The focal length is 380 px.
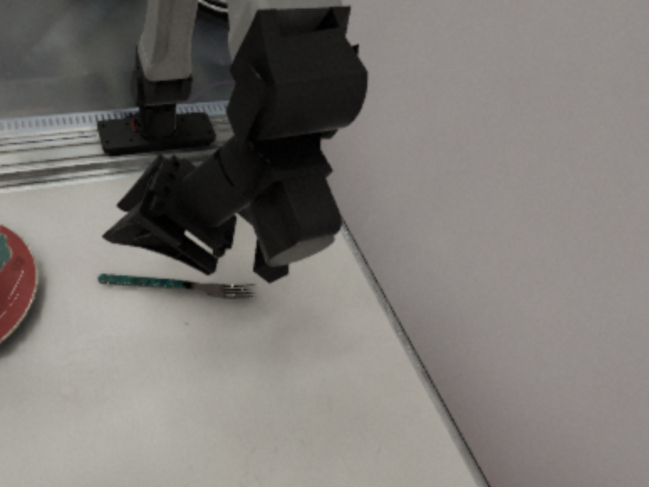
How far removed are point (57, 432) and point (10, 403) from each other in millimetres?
65

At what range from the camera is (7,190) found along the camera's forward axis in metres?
0.492

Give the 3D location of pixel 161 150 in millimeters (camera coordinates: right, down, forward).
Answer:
(-290, -164, 638)

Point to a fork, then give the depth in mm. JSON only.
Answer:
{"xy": [118, 279], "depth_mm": 467}

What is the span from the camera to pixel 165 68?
497mm

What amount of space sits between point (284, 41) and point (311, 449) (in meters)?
0.428

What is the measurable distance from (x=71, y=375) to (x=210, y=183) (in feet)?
0.972

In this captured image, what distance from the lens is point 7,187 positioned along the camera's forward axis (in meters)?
0.499

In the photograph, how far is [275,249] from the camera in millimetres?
294

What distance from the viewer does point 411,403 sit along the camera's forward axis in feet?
1.804

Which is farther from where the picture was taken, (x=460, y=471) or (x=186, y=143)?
(x=186, y=143)

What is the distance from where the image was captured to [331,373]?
20.75 inches

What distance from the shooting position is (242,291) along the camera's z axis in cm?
54.4

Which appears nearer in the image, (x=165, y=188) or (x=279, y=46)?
(x=279, y=46)

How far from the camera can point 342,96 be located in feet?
0.879

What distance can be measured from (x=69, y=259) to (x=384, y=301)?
0.501m

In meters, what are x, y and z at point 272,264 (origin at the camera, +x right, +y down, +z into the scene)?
(-0.048, 0.018, 0.319)

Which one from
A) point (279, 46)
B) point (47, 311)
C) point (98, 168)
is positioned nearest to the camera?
point (279, 46)
